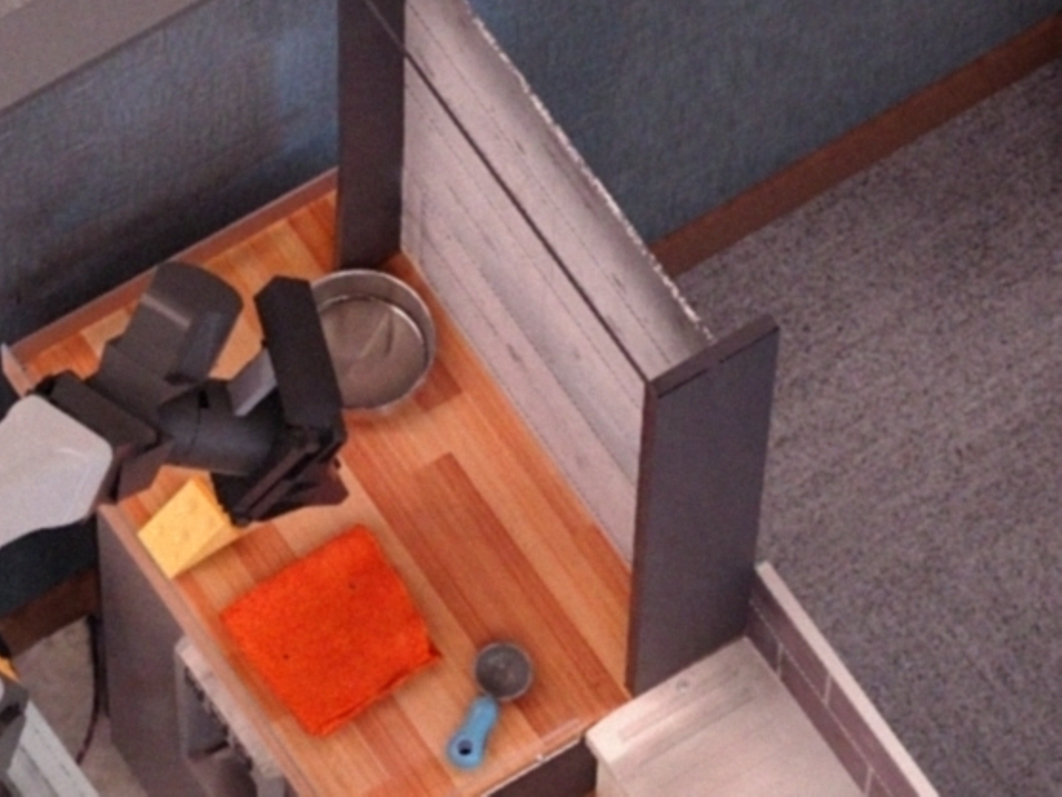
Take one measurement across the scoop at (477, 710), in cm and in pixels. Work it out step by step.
Physical span ≈ 8.6 cm
Edges: (448, 760), (517, 646)
Span in pixels = √((517 - 448)² + (760 - 646)²) = 133 px
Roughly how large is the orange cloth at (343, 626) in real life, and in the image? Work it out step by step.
Physical span ≈ 10.6 cm
Edges: (264, 680), (403, 587)
Span in pixels = √((403 - 264)² + (680 - 587)²) = 167 px
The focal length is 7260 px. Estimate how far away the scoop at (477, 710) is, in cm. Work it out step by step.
Depth = focal length × physical span / span in pixels = 7260 × 8.6 / 133 = 469.4 cm
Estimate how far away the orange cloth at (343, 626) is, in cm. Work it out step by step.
Depth = focal length × physical span / span in pixels = 7260 × 10.6 / 167 = 460.8 cm
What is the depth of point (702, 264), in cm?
526.1
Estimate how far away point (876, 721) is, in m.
4.38
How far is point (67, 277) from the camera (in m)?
4.71
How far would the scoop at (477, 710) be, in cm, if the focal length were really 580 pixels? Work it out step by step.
Depth = focal length × physical span / span in pixels = 580 × 8.6 / 133 = 37.5 cm
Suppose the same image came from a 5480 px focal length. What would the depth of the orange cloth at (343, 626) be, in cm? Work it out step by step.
Depth = focal length × physical span / span in pixels = 5480 × 10.6 / 167 = 347.8 cm
